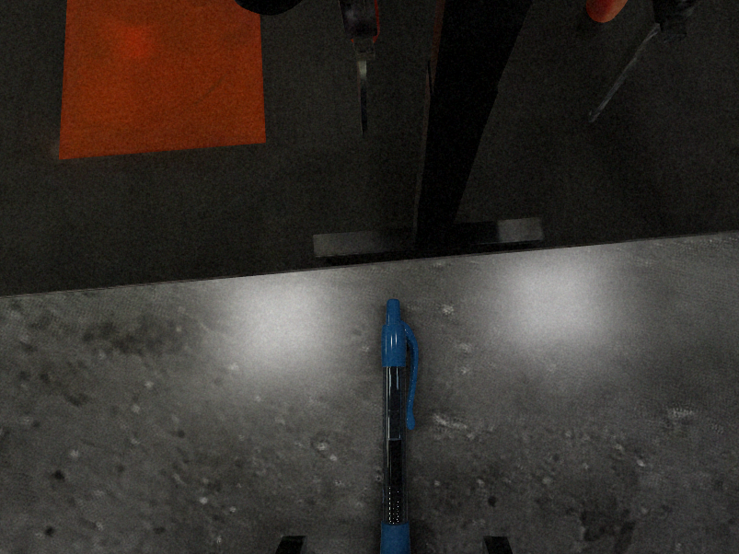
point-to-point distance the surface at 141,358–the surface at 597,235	1.25 metres
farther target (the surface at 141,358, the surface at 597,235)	The surface at 597,235
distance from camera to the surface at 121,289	0.20 metres
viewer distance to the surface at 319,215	1.24 metres
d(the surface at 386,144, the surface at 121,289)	1.17 metres
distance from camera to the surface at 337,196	1.25 metres
